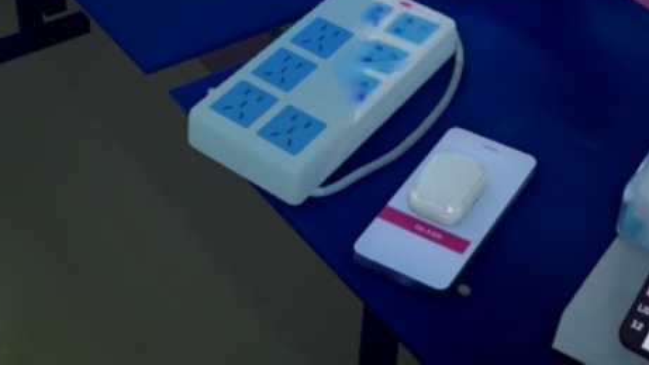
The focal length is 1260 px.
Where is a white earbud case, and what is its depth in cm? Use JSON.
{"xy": [462, 182], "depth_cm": 82.2}
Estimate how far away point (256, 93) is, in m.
0.89
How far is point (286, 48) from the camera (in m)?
0.93
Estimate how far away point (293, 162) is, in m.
0.83
